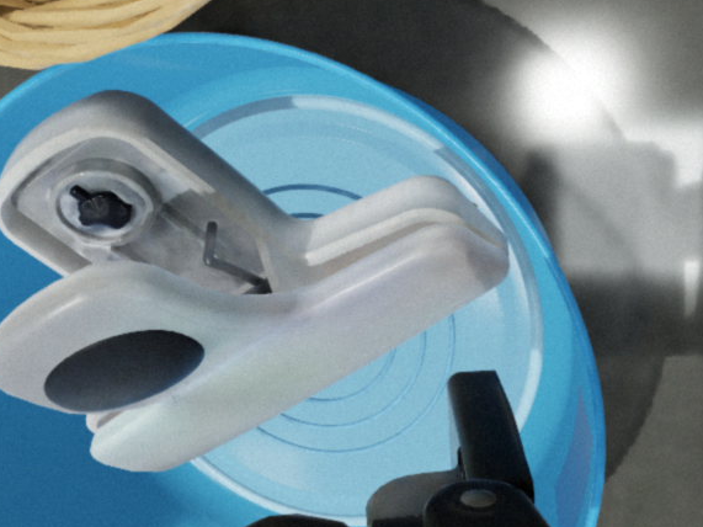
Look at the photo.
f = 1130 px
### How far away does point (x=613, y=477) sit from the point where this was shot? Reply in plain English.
Point (x=613, y=477) is at a depth of 21.1 cm.

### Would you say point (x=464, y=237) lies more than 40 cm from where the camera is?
No

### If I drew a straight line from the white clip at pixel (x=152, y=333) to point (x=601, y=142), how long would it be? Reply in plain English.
A straight line from the white clip at pixel (x=152, y=333) to point (x=601, y=142) would be 8.5 cm long.

